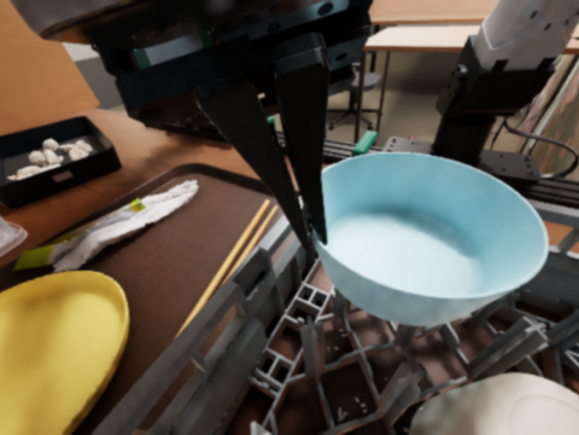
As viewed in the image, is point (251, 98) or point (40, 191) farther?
point (40, 191)

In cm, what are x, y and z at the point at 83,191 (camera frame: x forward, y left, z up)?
(45.1, 35.1, 4.5)

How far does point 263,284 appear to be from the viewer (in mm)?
182

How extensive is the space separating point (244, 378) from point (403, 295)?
0.495 ft

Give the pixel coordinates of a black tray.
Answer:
[74,173]

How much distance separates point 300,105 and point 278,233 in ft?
0.353

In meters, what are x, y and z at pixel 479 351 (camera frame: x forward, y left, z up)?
(0.198, -0.162, -0.113)

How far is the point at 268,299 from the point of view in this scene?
213 mm

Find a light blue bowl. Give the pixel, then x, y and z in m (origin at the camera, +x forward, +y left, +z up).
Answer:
(450,239), at (0.164, -0.113, -0.016)

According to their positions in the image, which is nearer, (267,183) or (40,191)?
(267,183)

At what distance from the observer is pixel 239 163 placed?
1.555 feet

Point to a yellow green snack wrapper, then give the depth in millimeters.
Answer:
(51, 250), 307 millimeters

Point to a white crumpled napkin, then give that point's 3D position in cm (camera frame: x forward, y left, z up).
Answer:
[165,203], at (37.4, 17.8, 2.0)

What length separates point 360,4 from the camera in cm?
9.4

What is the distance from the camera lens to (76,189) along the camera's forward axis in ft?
1.507

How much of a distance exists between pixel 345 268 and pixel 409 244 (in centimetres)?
8.7

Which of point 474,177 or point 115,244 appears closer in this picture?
point 474,177

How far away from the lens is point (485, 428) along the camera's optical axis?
92 mm

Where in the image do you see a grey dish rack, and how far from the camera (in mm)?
(227,380), 164 mm

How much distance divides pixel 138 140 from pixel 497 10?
0.661m

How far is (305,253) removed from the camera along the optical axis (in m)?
0.263

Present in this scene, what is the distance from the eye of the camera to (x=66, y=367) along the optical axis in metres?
0.224
